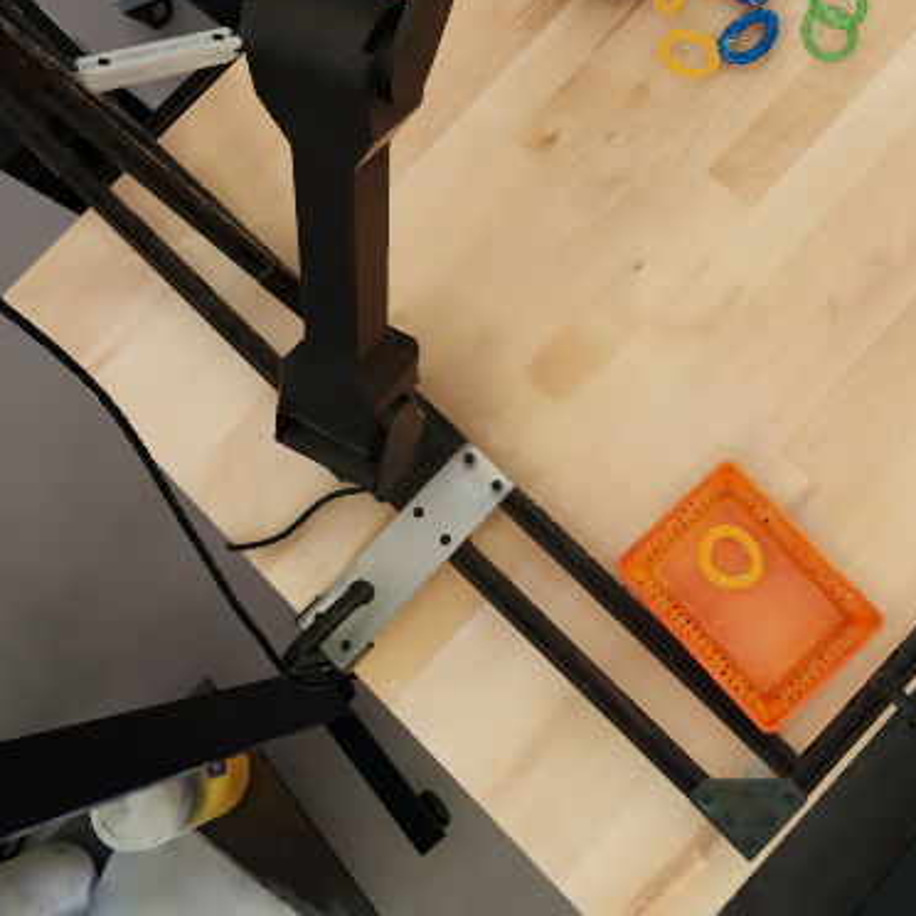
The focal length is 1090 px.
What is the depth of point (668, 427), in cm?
83.3
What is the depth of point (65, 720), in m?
1.696
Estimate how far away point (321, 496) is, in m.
0.853
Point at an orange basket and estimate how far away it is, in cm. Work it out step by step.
Position in the image: (749, 636)
Endpoints: (669, 512), (829, 679)
Apparent size = √((829 - 669)² + (679 - 512)²) = 231 px
Real size ≈ 15.6 cm
Depth = focal length × real size / apparent size = 1090 × 15.6 / 231 = 73.6 cm
